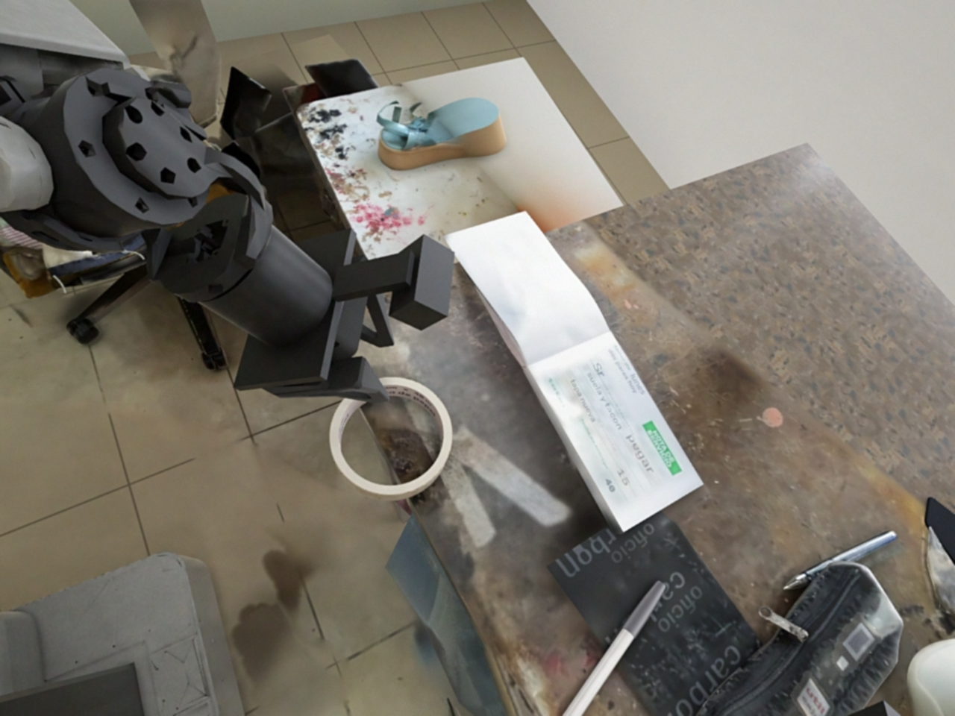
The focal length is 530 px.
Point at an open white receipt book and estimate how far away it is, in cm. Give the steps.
Location: (534, 292)
Edge pixels: (493, 220), (659, 510)
Size in the image = √((659 - 493)² + (510 - 220)²) = 334 px
True size ≈ 32.3 cm
Distance from the camera = focal length × true size / size in the image = 530 × 32.3 / 334 = 51.3 cm
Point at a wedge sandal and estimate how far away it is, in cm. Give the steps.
Location: (427, 145)
Edge pixels: (379, 136), (503, 131)
Size in the image = √((503 - 379)² + (136 - 131)²) = 124 px
True size ≈ 23.7 cm
Distance from the camera = focal length × true size / size in the image = 530 × 23.7 / 124 = 101.3 cm
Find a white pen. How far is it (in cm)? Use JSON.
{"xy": [606, 663], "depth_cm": 39.0}
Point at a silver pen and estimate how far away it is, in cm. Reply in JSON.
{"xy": [884, 538], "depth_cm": 47.2}
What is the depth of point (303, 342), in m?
0.307
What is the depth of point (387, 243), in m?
0.947
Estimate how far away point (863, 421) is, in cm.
53.4
